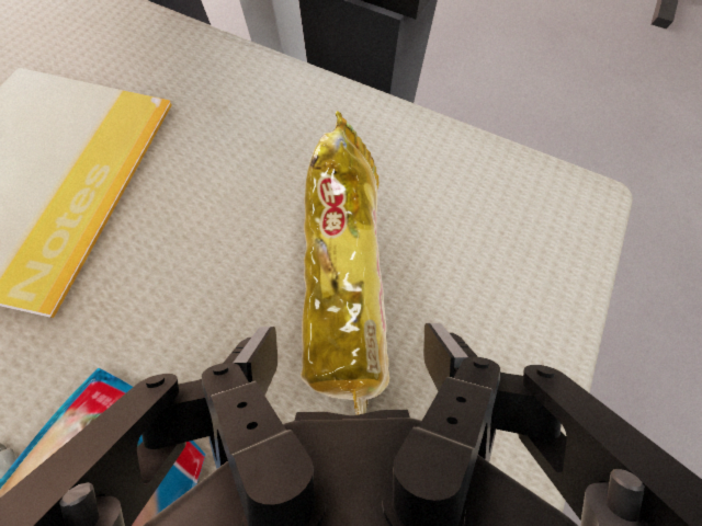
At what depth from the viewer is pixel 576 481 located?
7.7cm

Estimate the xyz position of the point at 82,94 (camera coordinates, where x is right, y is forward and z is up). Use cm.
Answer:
(-25.2, 28.8, 15.9)

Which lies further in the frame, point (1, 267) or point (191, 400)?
point (1, 267)

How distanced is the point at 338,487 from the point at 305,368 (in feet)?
0.321

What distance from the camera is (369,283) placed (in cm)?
17.4

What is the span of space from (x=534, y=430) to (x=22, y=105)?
0.445 m

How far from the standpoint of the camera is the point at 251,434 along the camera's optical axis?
0.067 meters

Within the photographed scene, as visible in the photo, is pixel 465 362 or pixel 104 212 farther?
pixel 104 212

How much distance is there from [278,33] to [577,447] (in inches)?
29.13

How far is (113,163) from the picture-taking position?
0.869 feet

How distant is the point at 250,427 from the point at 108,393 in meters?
0.179

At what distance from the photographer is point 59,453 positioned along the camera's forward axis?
0.070 meters

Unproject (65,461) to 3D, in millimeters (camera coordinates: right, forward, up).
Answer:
(-63, 67, -44)

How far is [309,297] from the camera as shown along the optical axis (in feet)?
0.556

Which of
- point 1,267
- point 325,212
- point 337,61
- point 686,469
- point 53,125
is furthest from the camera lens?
point 337,61

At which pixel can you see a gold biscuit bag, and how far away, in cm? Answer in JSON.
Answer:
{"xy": [327, 355], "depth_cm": 15.7}

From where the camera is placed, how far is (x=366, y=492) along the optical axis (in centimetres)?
6.0

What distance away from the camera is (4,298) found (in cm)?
22.1
